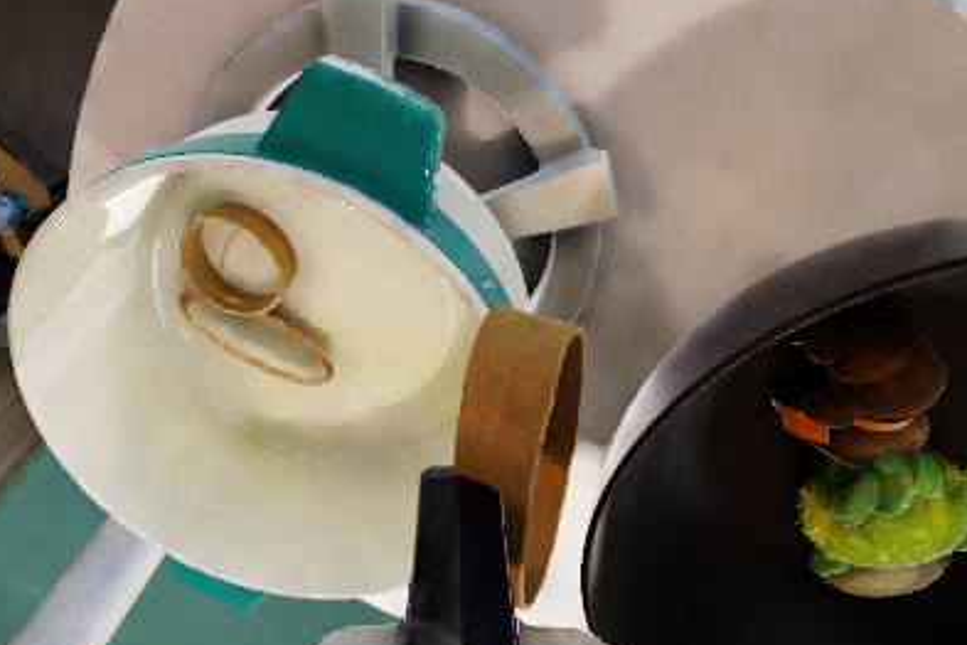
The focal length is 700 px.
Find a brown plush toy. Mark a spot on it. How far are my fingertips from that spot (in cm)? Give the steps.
Where the fingertips would meet: pixel (459, 504), depth ≈ 11.4 cm
Brown plush toy: pixel (867, 377), depth ≈ 17.3 cm
Ahead = object depth − fingertip depth = 17.3 − 11.4 = 5.9 cm
Right of the fingertips ≈ 10.1 cm
Down from the fingertips ≈ -2.0 cm
Straight-line distance = √(ahead² + right² + down²) = √(5.9² + 10.1² + (-2.0)²) = 11.9 cm
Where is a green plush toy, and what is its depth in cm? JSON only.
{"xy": [852, 513], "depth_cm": 19.2}
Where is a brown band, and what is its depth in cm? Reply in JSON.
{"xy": [508, 436], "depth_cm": 9.7}
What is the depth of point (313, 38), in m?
0.189
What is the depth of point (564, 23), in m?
0.189
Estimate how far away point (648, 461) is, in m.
0.213
